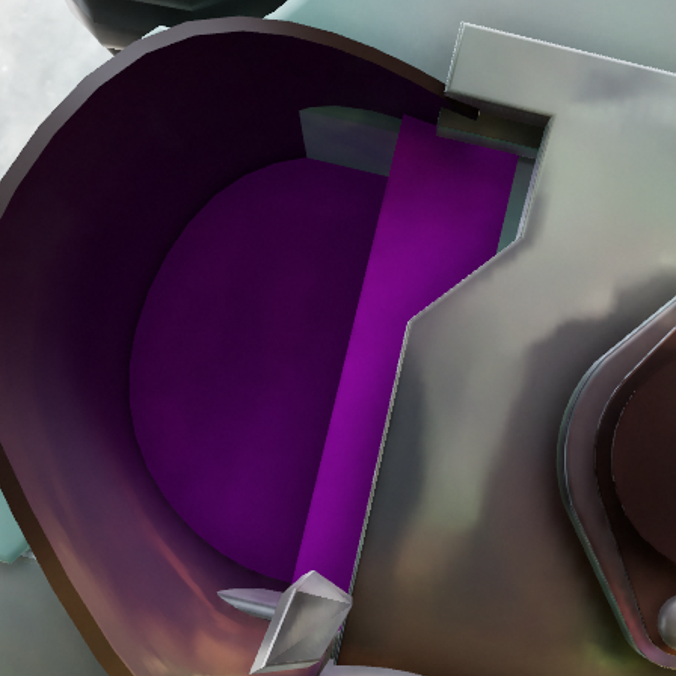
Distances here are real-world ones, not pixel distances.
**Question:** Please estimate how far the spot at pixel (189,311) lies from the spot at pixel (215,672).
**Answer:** ~6.3 cm

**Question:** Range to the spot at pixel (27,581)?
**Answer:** ~12.7 cm

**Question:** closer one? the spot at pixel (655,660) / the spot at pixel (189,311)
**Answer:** the spot at pixel (655,660)

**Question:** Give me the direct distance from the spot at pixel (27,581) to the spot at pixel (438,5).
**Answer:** ~8.2 cm

